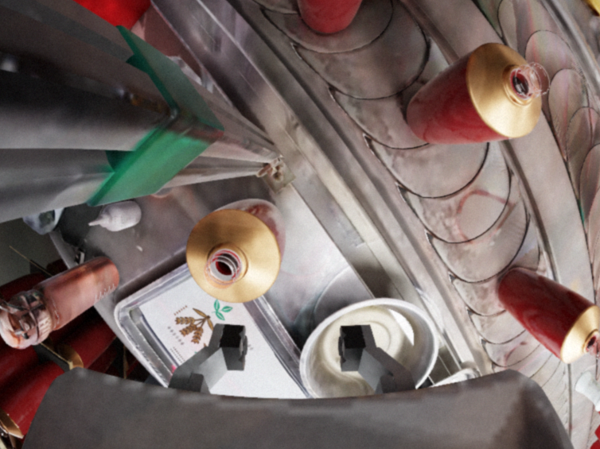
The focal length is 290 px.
The spot at pixel column 493, row 389 or the squeeze bottle located at column 120, row 214, farther from camera? squeeze bottle located at column 120, row 214
Which object lies further away from the lens, the red bottle located at column 532, row 299 or the steel tray located at column 156, row 362? steel tray
At what distance from the camera does the spot at pixel column 186, row 218 appear, in millimetres? Just the number. 390
